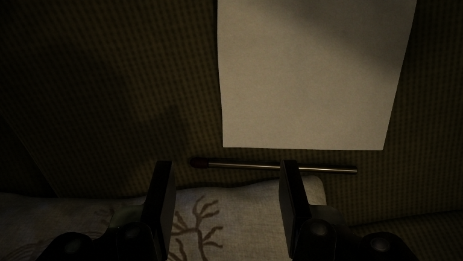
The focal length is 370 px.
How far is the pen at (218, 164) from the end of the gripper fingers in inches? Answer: Approx. 8.0 in
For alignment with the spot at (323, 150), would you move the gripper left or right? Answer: Right
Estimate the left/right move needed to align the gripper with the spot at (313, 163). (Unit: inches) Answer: Right: 3.5 in
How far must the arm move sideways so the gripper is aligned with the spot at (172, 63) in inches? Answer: Left: 2.0 in
